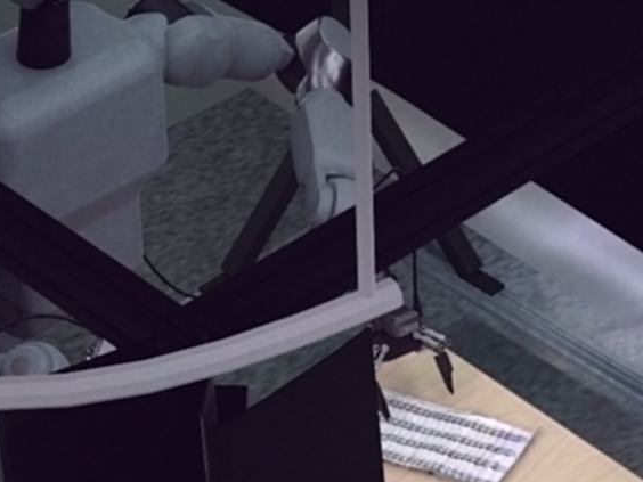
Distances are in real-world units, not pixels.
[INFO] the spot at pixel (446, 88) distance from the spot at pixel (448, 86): 0.01 m
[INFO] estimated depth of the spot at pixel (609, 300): 5.69 m
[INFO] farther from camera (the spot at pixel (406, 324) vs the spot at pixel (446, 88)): the spot at pixel (446, 88)
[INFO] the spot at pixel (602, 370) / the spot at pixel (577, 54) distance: 0.56 m
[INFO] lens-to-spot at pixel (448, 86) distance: 5.91 m
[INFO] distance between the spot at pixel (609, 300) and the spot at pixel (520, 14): 0.54 m
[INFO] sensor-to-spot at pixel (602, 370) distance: 5.49 m
